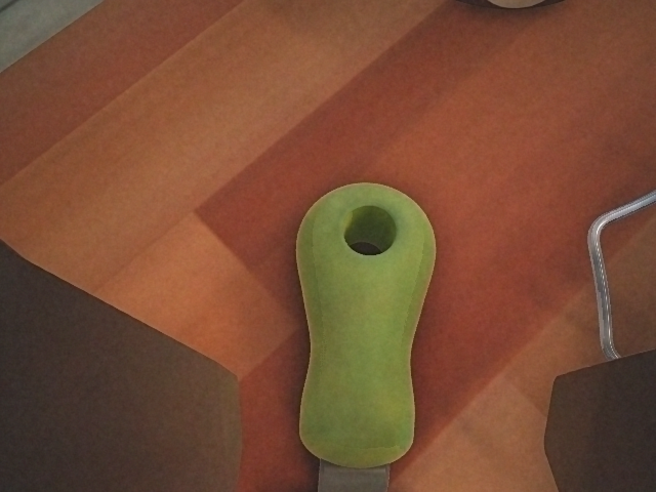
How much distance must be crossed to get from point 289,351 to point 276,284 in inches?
0.49

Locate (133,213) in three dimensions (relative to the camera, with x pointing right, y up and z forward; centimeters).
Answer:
(-3.6, 0.6, 14.6)

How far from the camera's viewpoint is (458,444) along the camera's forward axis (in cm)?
13.4

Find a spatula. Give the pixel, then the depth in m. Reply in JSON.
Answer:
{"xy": [370, 352], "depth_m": 0.121}

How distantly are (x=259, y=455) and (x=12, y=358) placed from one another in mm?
103

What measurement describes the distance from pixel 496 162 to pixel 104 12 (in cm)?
8.4

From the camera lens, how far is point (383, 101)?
15.5 centimetres

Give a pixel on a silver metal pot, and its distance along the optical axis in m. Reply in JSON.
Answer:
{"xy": [605, 338], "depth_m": 0.116}

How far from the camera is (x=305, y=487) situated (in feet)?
0.429

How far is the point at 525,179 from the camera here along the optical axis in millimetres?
150

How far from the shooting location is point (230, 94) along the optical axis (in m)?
0.155

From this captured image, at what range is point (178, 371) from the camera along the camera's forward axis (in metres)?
0.064

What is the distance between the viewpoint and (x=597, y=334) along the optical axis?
0.461ft

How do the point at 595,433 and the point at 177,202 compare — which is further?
the point at 177,202

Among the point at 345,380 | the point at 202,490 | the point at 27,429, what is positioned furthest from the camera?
the point at 345,380

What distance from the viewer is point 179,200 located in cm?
14.7

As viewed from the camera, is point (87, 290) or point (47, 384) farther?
point (87, 290)

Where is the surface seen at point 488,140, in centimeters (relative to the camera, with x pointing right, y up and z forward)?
(3.1, 2.0, 15.3)

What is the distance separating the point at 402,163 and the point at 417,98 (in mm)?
14
